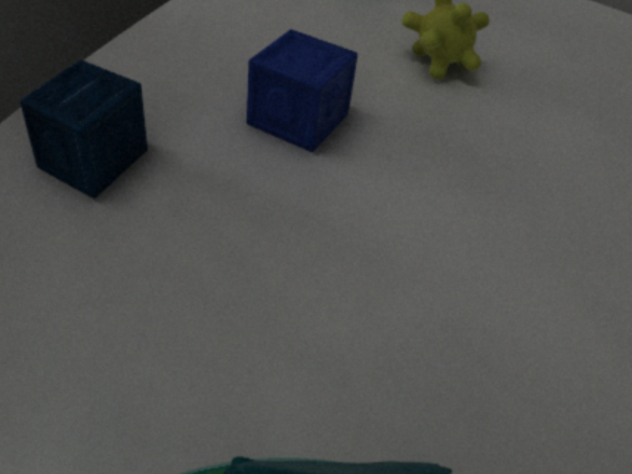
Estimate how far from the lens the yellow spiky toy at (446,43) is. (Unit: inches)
16.8 in

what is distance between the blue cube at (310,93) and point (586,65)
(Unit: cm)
32.1 cm

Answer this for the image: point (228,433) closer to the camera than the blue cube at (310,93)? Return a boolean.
true

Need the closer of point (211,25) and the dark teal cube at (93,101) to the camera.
the dark teal cube at (93,101)

